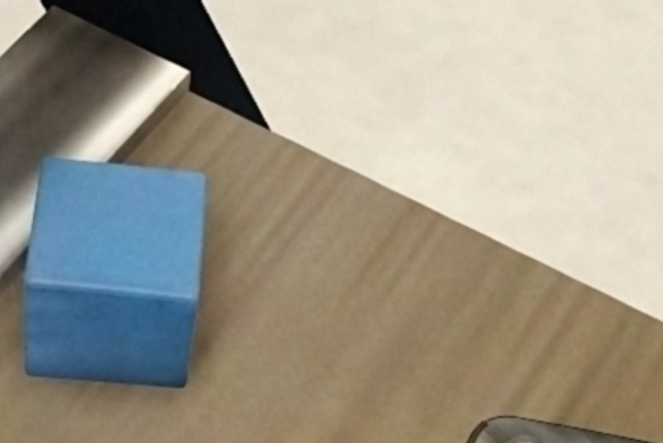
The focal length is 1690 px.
Input: Not the length, the width: how wide is the blue cube seen at column 92, row 227?
(A) 52 millimeters
(B) 89 millimeters
(C) 30 millimeters
Output: (C) 30 millimeters
Input: Report the depth value at the blue cube seen at column 92, row 227.
(A) 503 millimeters
(B) 1433 millimeters
(C) 849 millimeters
(D) 298 millimeters
Output: (D) 298 millimeters
